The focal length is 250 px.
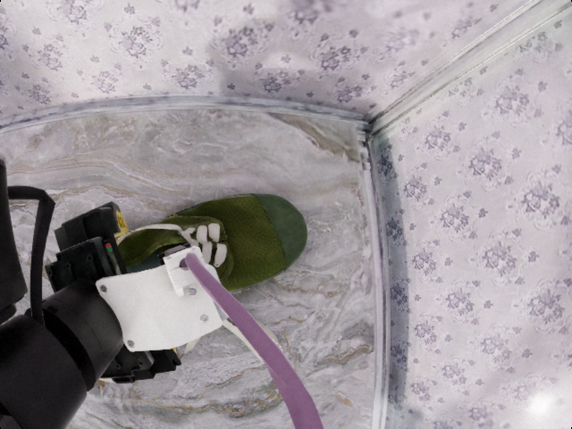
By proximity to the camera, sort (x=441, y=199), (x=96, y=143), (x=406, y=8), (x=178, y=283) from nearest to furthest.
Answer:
(x=178, y=283) < (x=406, y=8) < (x=96, y=143) < (x=441, y=199)

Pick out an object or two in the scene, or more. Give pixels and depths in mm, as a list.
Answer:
- lace (177, 227): 203 mm

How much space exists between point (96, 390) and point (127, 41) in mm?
417

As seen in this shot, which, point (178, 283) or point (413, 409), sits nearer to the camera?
point (178, 283)

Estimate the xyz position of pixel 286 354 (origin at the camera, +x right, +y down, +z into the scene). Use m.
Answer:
(0.001, 0.177, 0.277)

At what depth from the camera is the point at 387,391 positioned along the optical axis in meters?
0.366

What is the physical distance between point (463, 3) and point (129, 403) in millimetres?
603

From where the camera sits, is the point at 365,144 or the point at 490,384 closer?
the point at 490,384

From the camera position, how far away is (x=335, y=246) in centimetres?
32.1

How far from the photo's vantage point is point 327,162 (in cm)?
33.8

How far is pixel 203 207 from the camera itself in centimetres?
24.8

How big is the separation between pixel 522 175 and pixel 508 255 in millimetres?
92

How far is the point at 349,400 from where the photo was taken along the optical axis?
0.290 meters

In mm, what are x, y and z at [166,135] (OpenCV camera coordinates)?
(-151, -100, 275)

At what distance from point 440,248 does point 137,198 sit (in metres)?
0.406

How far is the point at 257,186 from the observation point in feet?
0.988

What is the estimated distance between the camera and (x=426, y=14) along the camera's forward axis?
0.551 feet

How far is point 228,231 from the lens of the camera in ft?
0.779
